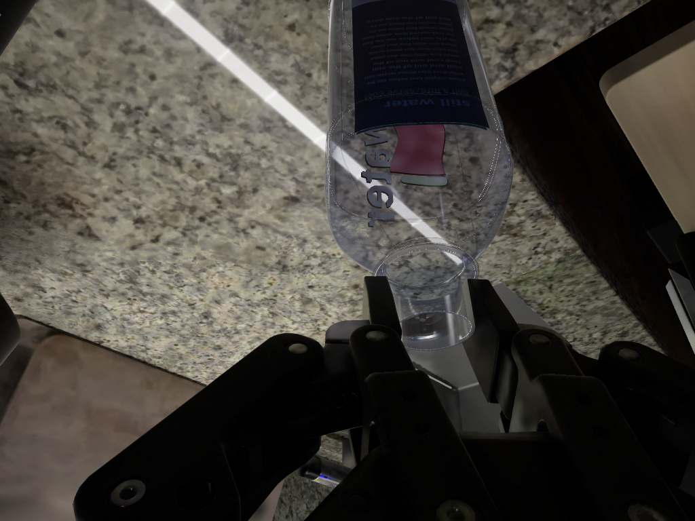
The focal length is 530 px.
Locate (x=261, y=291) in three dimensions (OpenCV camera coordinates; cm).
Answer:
(-9.0, 3.2, 56.0)

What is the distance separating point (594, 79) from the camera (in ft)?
4.631

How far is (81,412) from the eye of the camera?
25.14 inches

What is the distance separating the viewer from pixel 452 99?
0.170 meters

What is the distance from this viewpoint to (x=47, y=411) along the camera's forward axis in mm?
612

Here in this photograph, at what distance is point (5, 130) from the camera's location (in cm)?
38.6

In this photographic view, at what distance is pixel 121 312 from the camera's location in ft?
1.957

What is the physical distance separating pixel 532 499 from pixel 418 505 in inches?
0.86

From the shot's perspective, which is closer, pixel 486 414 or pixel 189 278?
pixel 189 278

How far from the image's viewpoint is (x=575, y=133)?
1027mm

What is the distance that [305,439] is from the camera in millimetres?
120

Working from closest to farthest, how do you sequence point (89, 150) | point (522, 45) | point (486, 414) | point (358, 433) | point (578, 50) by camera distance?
point (358, 433)
point (522, 45)
point (89, 150)
point (486, 414)
point (578, 50)

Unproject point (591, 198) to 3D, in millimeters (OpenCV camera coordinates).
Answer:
(390, -99, 852)

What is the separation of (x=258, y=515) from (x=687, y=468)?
80.4 centimetres

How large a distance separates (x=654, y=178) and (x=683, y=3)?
104.7 cm

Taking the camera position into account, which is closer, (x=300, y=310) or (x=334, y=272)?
(x=334, y=272)

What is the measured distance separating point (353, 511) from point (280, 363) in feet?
0.126
